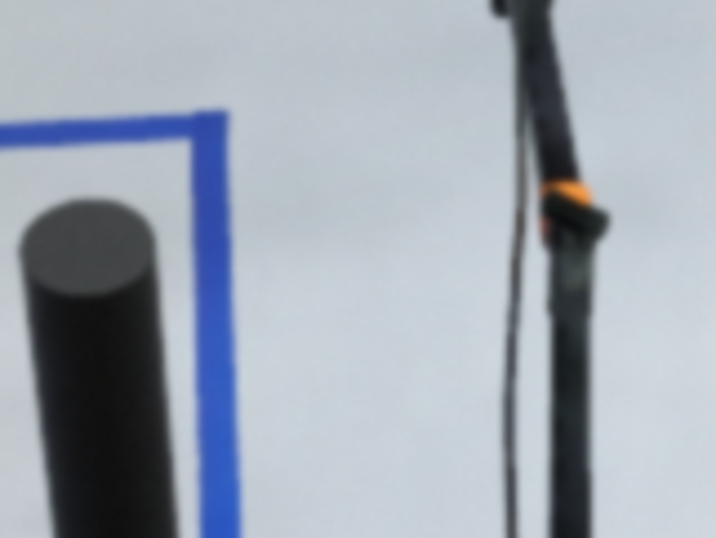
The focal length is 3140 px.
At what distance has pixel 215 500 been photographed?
1.827m

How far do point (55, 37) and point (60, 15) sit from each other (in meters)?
0.022

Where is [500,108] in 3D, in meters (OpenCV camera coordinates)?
(0.093, -0.105, 2.051)

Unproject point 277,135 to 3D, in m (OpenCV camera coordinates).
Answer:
(-0.052, -0.087, 2.036)

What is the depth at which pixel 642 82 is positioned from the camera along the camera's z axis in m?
2.068

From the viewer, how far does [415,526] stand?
181.2 centimetres

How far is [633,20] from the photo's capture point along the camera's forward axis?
2.110 meters

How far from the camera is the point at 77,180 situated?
2010 mm

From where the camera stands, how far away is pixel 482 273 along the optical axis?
1949mm

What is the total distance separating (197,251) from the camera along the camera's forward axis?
1.965 m

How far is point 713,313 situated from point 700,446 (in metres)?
0.108

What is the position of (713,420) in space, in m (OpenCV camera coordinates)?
(0.211, 0.090, 1.865)

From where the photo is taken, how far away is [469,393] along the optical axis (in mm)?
1881

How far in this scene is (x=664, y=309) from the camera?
192.7cm
